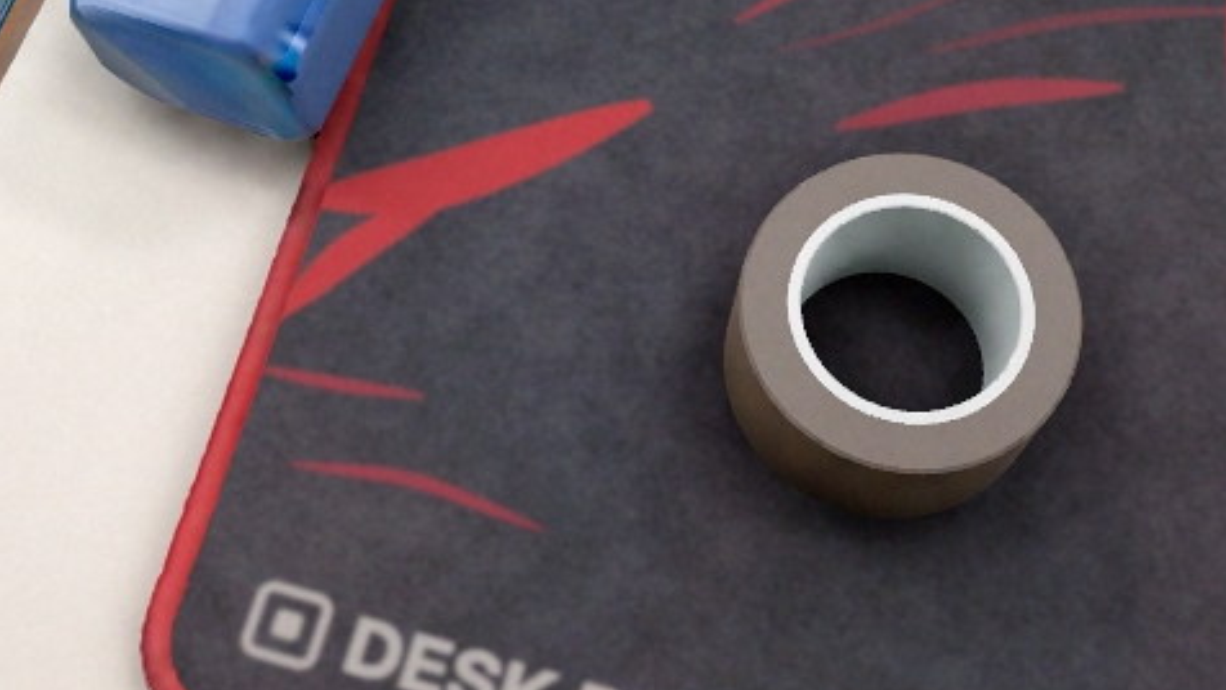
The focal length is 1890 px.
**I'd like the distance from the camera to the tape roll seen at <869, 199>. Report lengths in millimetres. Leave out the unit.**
274

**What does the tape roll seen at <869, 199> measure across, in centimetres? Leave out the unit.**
4.9

